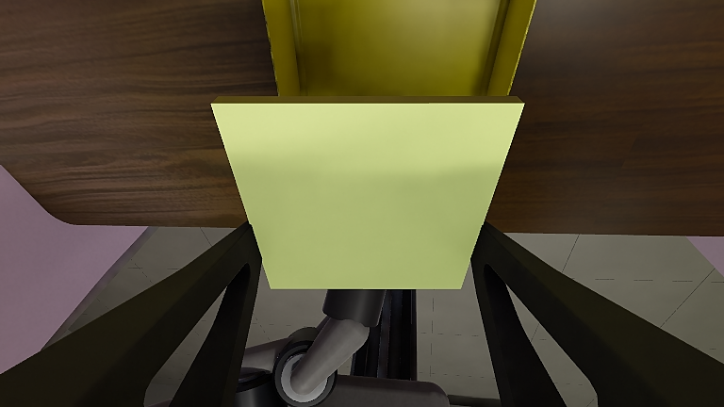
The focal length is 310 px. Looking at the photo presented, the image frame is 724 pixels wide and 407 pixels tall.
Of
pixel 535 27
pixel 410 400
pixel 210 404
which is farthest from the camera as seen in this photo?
pixel 410 400

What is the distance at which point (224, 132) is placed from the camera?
8.1 centimetres

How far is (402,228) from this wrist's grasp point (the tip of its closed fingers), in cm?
1.5

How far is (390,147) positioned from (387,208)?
2.2cm

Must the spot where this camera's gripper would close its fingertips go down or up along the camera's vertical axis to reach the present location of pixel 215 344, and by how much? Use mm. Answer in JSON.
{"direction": "down", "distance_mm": 31}

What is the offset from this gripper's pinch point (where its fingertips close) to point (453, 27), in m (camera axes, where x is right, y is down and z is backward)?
(0.076, -0.158, -0.148)

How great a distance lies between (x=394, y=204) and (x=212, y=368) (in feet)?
0.23

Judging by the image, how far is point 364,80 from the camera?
296 mm

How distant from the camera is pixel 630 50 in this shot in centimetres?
25.8

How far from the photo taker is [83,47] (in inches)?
12.34

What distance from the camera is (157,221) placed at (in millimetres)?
473

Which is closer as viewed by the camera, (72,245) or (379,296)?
(379,296)

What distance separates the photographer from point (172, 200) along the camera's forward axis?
43.9cm

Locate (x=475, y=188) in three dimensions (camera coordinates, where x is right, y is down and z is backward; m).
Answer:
(0.034, -0.004, -0.092)

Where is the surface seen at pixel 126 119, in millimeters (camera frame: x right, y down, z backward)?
(-275, -99, -362)

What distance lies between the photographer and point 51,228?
0.50 metres

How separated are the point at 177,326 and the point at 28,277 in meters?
0.62

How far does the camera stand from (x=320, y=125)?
0.08m

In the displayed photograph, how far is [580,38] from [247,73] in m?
0.30

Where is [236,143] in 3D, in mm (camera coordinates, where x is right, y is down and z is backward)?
(-34, -16, -83)

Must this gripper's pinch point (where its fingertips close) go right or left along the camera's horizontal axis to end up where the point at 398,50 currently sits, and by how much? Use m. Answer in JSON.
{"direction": "right", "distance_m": 0.031}

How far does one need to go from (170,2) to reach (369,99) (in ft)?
1.00

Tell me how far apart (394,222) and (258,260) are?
0.05 m

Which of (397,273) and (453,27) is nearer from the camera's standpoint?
(397,273)

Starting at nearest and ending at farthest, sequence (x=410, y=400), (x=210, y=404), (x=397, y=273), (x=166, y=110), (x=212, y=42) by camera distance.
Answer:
(x=210, y=404), (x=397, y=273), (x=212, y=42), (x=410, y=400), (x=166, y=110)

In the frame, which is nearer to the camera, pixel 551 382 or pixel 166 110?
pixel 551 382

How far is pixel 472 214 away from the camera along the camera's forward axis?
0.324ft
